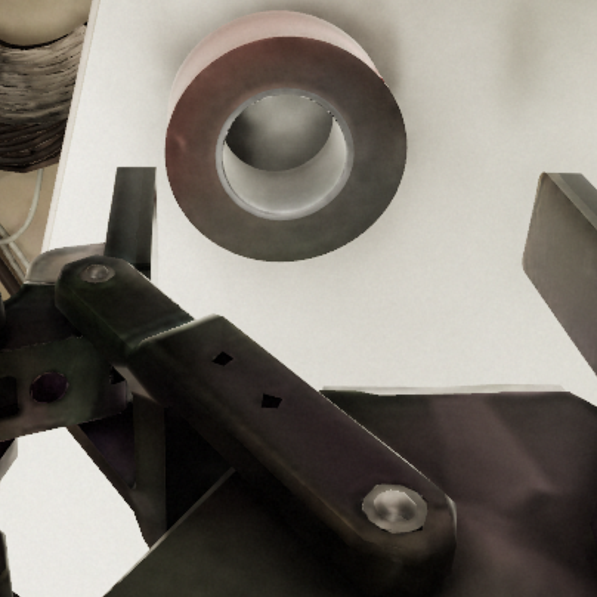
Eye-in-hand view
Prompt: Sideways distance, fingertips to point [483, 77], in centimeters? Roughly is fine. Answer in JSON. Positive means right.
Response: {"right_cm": 4}

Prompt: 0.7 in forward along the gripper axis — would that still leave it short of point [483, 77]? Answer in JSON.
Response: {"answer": true}

